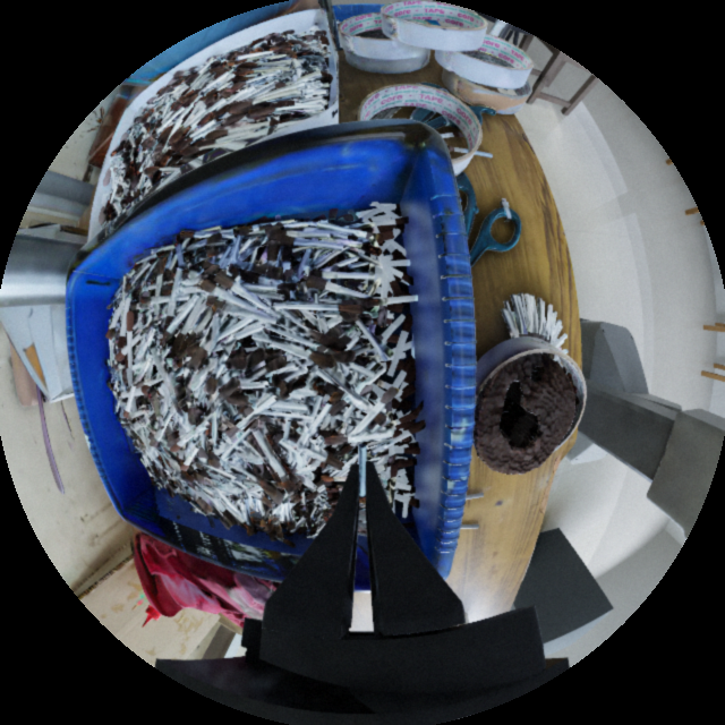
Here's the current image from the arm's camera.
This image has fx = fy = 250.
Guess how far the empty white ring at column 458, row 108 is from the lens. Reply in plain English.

Roughly 10.7 cm.

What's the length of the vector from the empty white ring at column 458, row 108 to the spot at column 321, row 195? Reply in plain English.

That's roughly 12.6 cm.

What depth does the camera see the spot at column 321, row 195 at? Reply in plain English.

Looks like 12.7 cm.

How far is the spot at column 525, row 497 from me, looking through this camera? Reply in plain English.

Maybe 17.3 cm.

